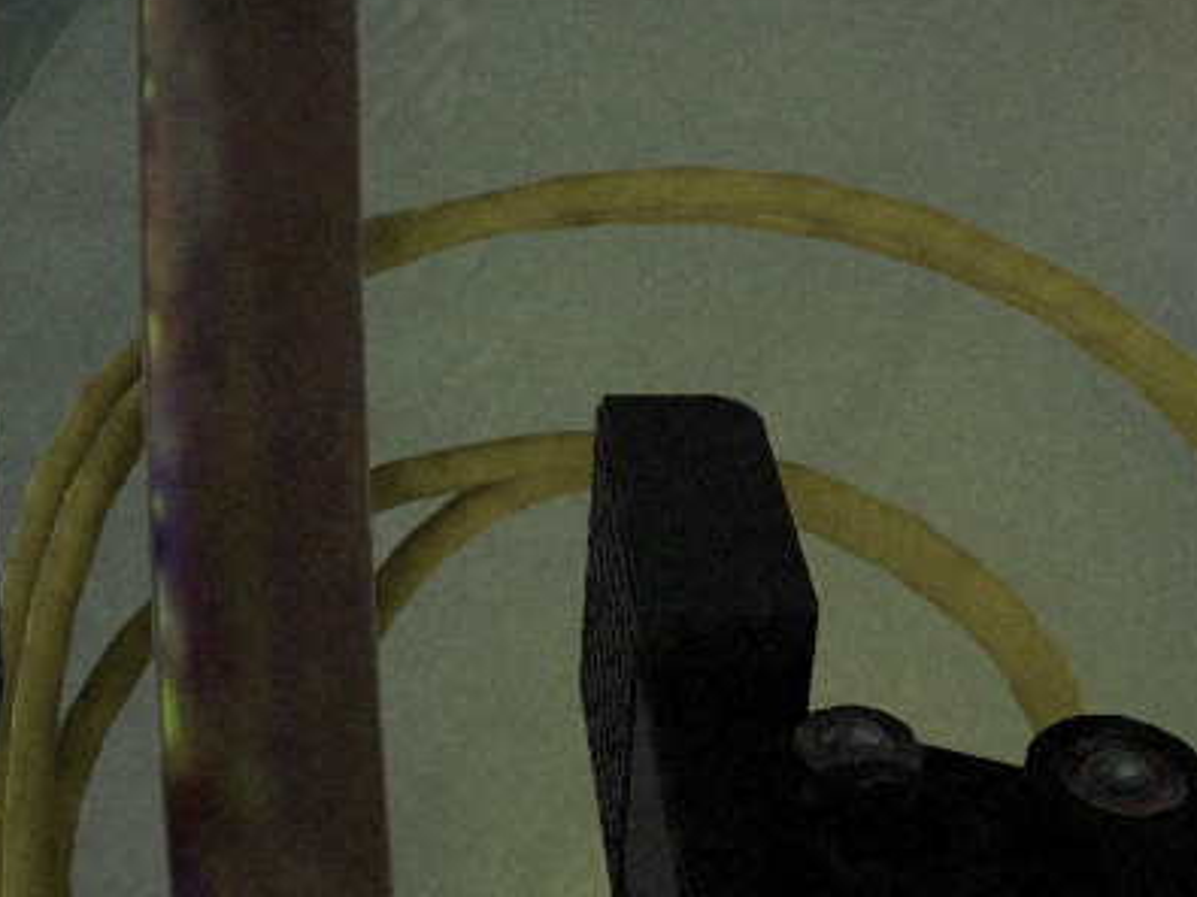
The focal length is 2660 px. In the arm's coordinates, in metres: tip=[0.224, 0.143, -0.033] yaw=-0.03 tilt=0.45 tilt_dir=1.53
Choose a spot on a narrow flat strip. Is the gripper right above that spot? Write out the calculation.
Narrow flat strip: pixel (216, 110)
Where the gripper would land: (290, 514)
Gap right in the picture ≈ -0.004 m
Gap up in the picture ≈ 0.023 m
Picture right, in the arm's axes = (cos(yaw), sin(yaw)) = (cos(-0.03), sin(-0.03)) = (1.000, -0.030)
Picture up, in the arm's axes = (-sin(yaw), cos(yaw)) = (0.030, 1.000)
Move = gap right × picture right + gap up × picture up = -0.004 × (1.000, -0.030) + 0.023 × (0.030, 1.000) = (-0.003, 0.023) m
Target = tip + move = (0.224, 0.143) + (-0.003, 0.023) = (0.221, 0.166) m
Distance to move = √((-0.003)² + 0.023²) = 0.023 m
Lined up (within 0.02 m)? 0.023 ≥ 0.02, so no
